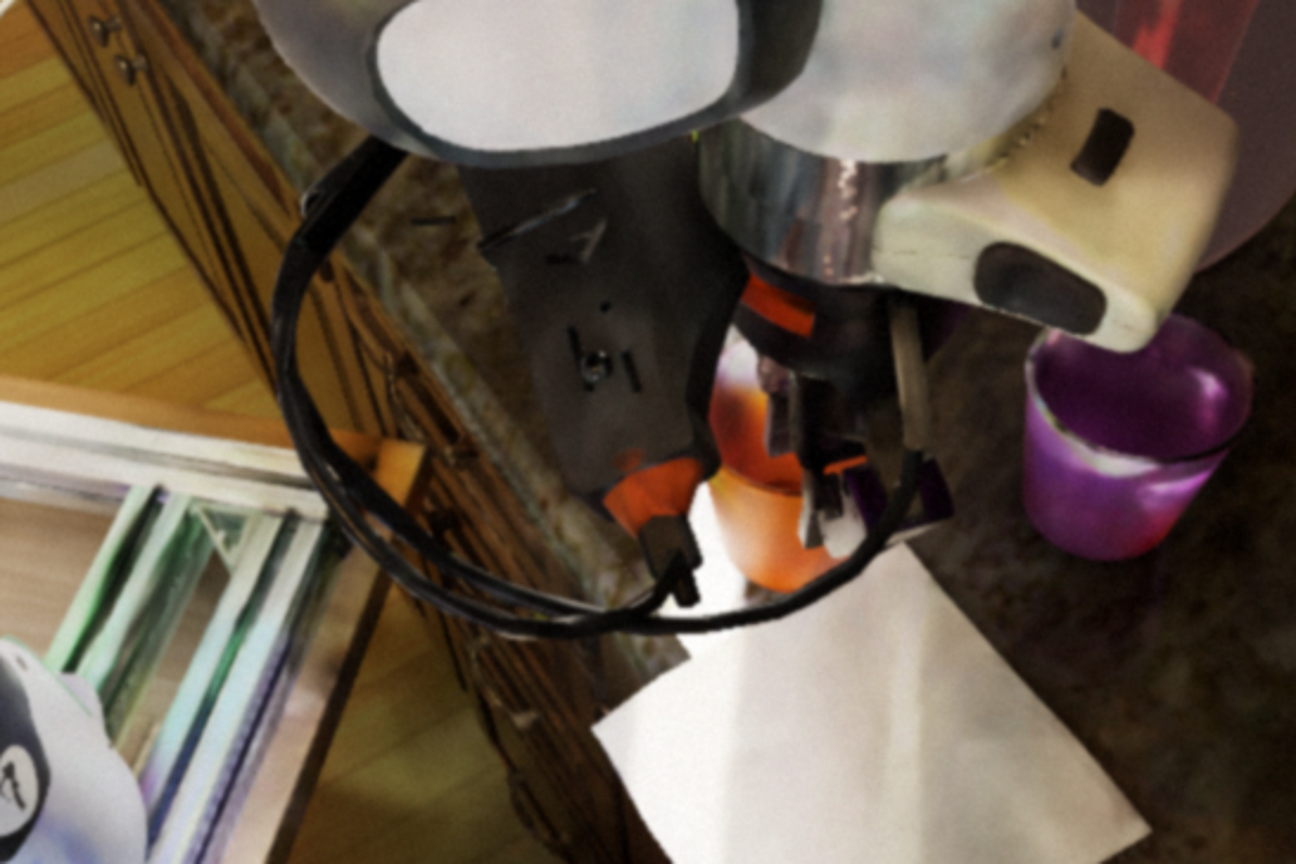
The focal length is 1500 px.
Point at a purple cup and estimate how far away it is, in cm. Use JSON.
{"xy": [1135, 409], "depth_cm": 62.5}
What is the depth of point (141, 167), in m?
1.90
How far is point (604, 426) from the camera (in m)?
0.36
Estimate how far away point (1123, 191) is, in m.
0.34
